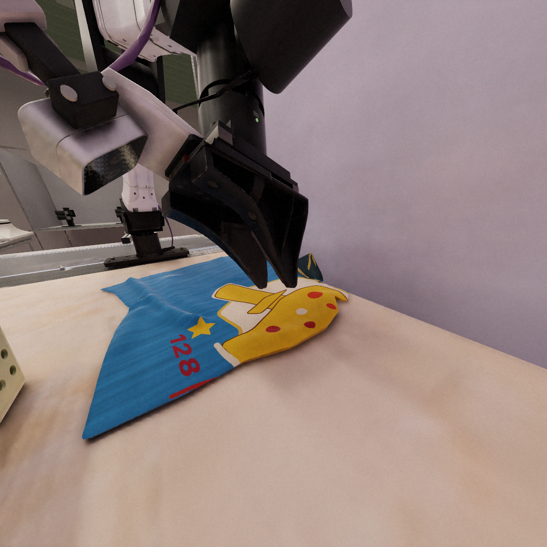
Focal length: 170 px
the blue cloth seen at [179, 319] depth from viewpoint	20.4 cm
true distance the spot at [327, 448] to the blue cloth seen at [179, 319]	18.2 cm
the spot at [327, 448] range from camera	9.8 cm
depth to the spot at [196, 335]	18.4 cm
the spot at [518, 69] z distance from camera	15.8 cm
